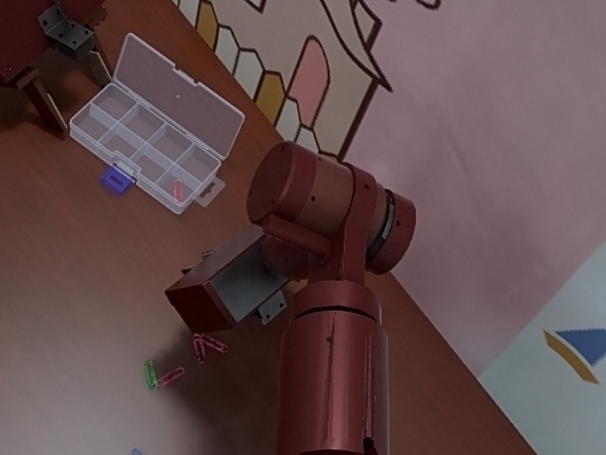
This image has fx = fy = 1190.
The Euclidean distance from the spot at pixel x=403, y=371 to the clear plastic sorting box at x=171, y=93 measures 340 mm.
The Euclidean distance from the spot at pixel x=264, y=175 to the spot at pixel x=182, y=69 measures 450 mm.
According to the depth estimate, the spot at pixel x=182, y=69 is 1210 mm from the camera.
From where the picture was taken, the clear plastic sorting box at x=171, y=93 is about 1128 mm away.
